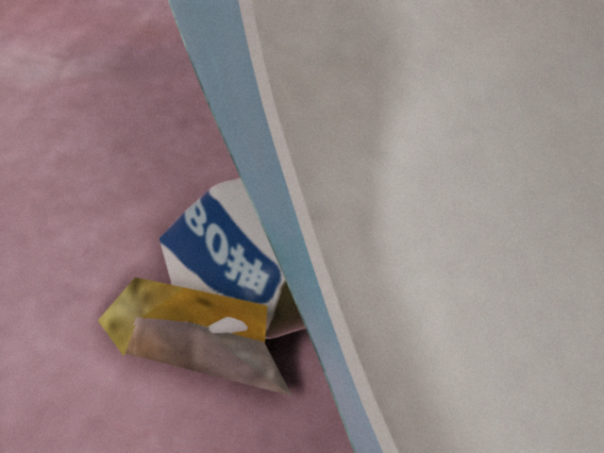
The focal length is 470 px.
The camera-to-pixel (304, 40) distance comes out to 131 millimetres.
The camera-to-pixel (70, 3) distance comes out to 320 millimetres.
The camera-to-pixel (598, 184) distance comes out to 129 millimetres.
